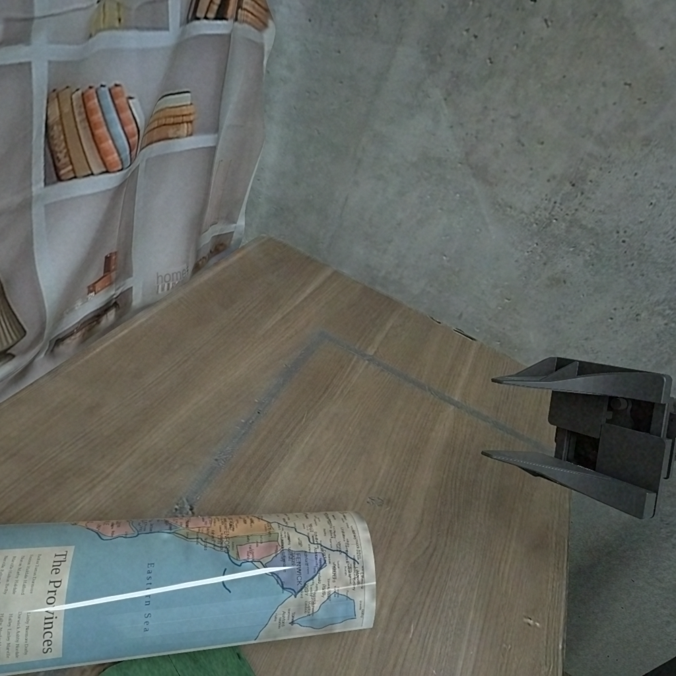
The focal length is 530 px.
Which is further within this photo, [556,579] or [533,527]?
[533,527]

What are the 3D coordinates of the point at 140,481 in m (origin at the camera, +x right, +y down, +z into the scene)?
(-0.233, 0.169, 0.622)

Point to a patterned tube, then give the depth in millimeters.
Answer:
(172, 601), 442 millimeters

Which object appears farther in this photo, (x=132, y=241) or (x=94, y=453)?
(x=132, y=241)

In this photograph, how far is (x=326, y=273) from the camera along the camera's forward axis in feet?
3.642

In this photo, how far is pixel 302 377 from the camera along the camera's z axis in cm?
84.4

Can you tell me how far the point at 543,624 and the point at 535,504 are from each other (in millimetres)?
183

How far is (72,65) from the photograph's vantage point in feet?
1.805

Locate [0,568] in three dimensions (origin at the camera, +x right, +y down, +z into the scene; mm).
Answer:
(-265, 181, 415)

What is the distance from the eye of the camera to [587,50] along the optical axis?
78.7 cm

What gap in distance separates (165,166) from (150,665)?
64.9cm

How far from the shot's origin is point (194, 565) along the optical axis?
0.459 m

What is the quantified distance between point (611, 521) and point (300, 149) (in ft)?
3.476

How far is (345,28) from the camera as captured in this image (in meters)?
0.900

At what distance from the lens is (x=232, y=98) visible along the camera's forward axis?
34.01 inches

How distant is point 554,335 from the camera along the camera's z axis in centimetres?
102.6

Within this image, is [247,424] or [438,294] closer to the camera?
[247,424]

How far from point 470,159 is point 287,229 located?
0.412 m
